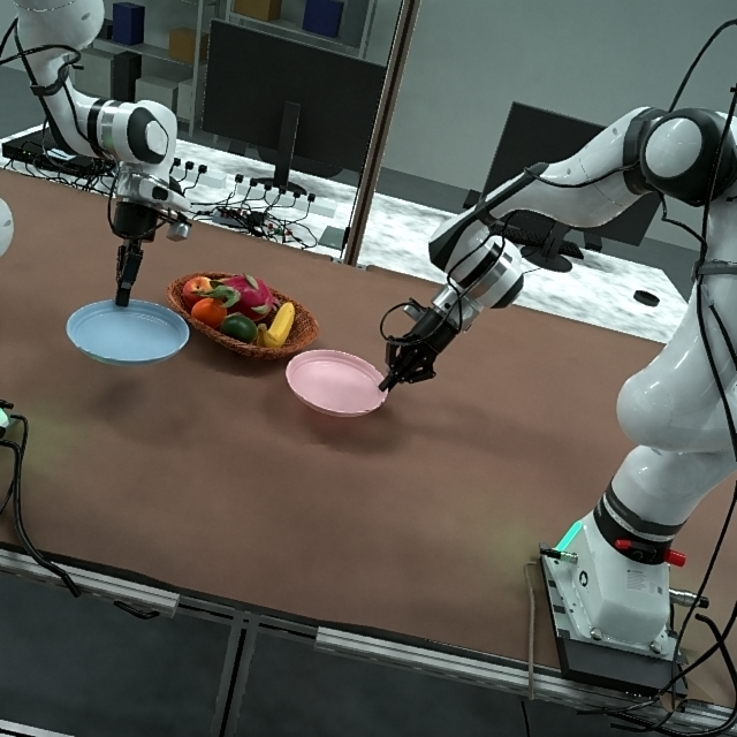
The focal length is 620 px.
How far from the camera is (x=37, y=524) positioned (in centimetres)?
86.7

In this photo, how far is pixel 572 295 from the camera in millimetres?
2064

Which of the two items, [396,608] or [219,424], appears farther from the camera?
[219,424]

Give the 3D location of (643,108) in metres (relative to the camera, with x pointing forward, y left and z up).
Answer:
(0.853, -0.375, 0.355)

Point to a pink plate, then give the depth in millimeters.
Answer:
[336,394], 1197 millimeters

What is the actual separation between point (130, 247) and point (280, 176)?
3.857ft

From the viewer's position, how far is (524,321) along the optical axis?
1790mm

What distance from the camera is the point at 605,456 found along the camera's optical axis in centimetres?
132.8

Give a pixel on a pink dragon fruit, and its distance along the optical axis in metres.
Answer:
(236, 296), 1.296 metres

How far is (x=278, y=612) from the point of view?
0.865 meters

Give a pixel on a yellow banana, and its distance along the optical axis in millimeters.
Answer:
(270, 336), 1264 millimeters

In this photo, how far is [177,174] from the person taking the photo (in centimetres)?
208.9

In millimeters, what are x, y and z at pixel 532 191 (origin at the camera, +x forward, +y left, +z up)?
(950, -250, 269)

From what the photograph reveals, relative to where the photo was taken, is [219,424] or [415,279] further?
[415,279]

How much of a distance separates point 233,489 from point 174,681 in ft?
2.526

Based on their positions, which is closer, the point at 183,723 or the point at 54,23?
the point at 54,23

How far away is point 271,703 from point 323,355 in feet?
2.855

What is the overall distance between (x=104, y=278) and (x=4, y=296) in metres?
0.218

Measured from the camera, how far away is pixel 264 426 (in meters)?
1.149

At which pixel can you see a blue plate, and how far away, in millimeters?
[145,326], 1145 millimeters

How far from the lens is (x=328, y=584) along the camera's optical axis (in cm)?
89.8
